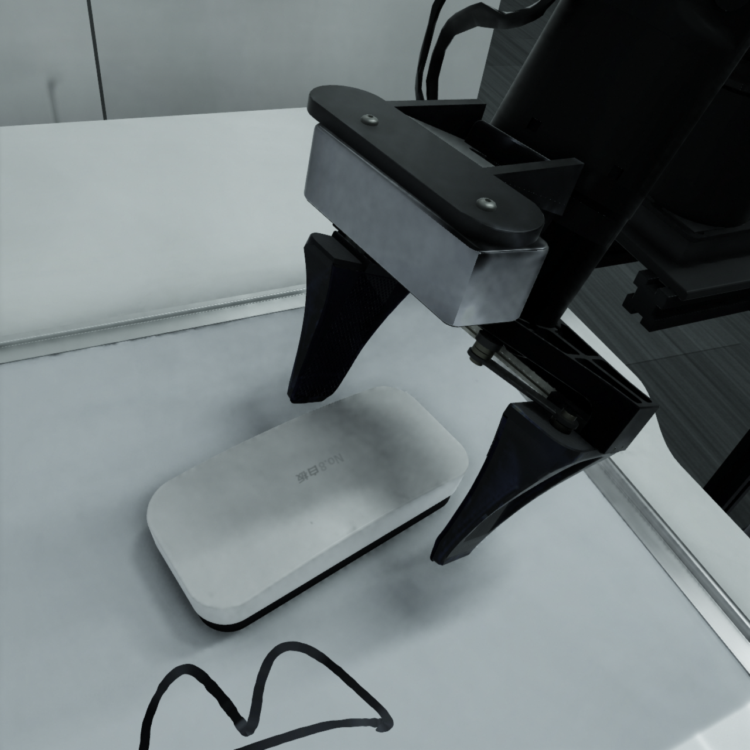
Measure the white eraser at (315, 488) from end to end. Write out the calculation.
Actual size ~ 12.7 cm
Endpoints: (173, 574), (434, 417)
Apparent size = sqrt((434 - 173)**2 + (574 - 417)**2) = 305 px
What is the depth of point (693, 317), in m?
0.465
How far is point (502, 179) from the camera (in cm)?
17.4
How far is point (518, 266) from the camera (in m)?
0.155
